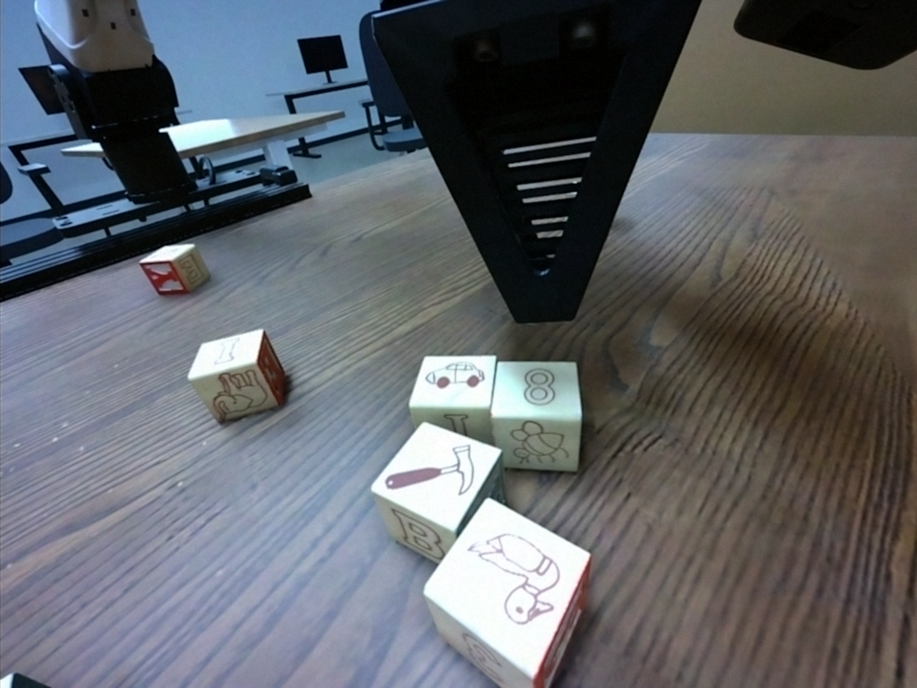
Question: Tell me the width of the cube at column 546, row 425 in the real world. Answer in centimetres.
Answer: 3.0

